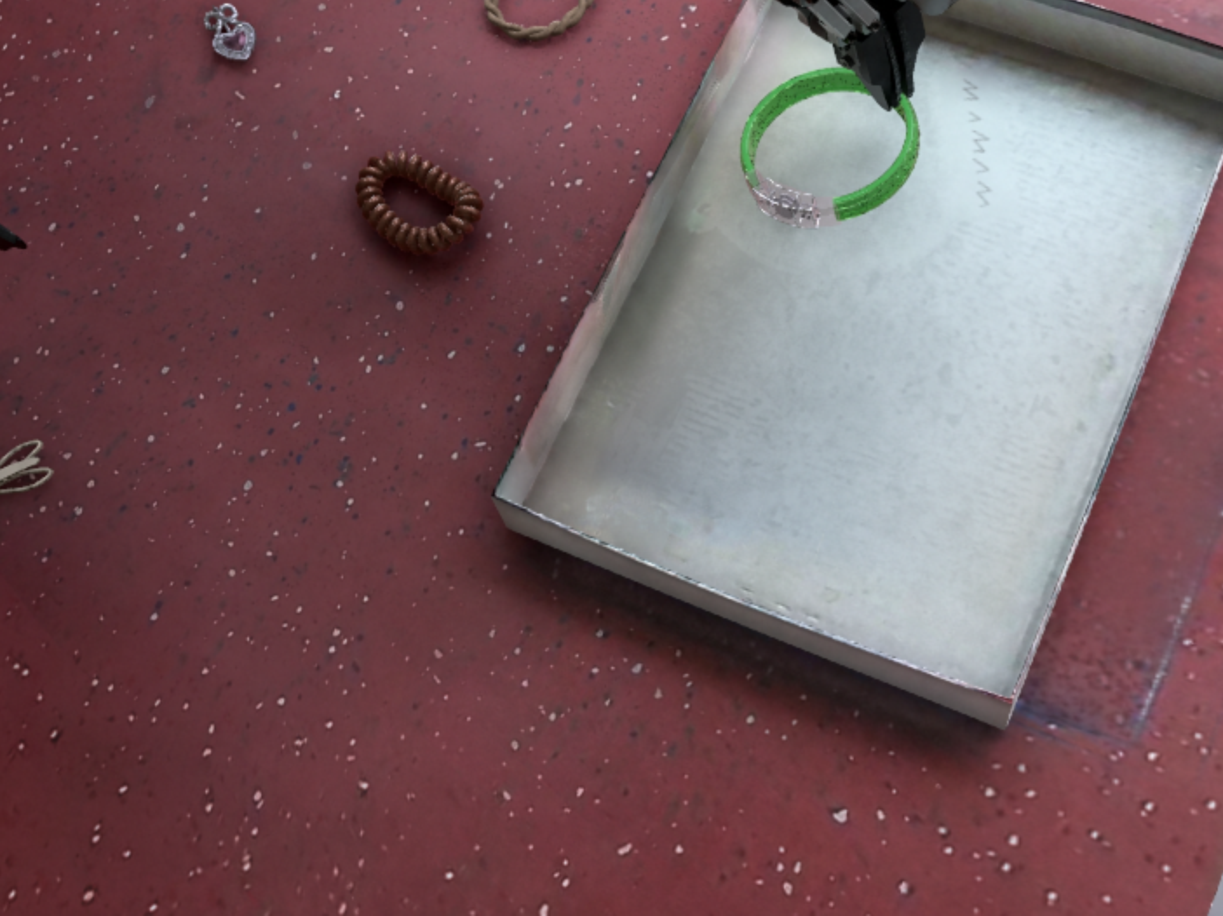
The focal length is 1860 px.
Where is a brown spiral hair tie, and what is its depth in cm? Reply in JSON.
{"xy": [467, 201], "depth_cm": 79.8}
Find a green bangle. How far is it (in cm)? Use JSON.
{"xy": [784, 208], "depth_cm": 76.4}
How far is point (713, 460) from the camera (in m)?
0.752
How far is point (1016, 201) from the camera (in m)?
0.783
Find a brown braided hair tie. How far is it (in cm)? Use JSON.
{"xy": [570, 18], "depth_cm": 84.9}
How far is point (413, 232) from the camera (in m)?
0.800
